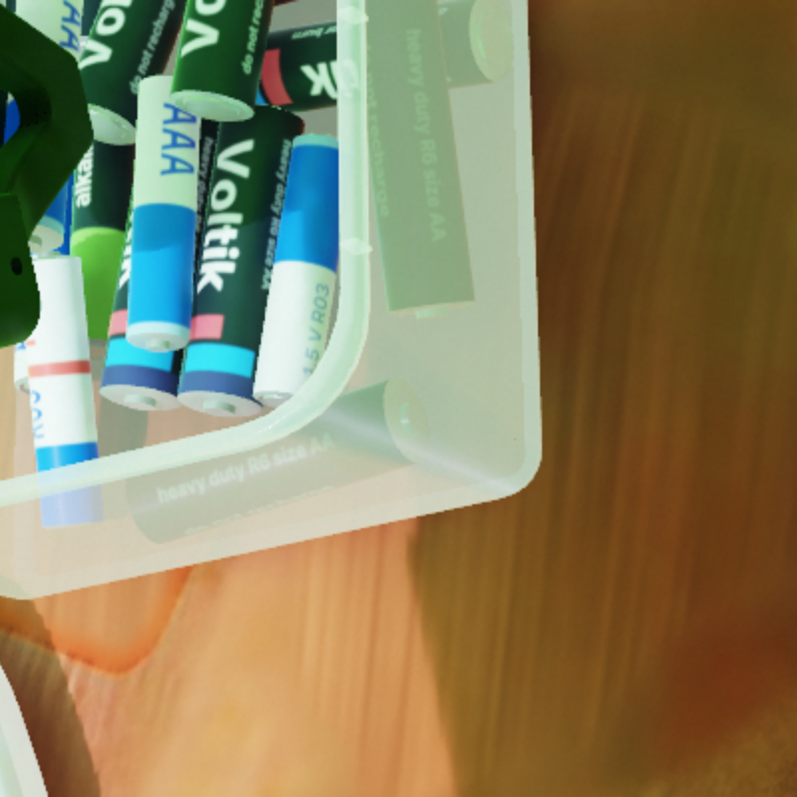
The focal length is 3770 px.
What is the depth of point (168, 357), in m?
0.61
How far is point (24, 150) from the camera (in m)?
0.55
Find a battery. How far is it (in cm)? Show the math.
Location: (256, 184)
Endpoints: (217, 415), (264, 103)
Span in pixels = sqrt((264 - 217)^2 + (415 - 103)^2) = 316 px
True span: about 5.2 cm
Depth = focal length * true span / span in pixels = 3770 * 5.2 / 316 = 62.0 cm
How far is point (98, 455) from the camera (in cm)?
62.0
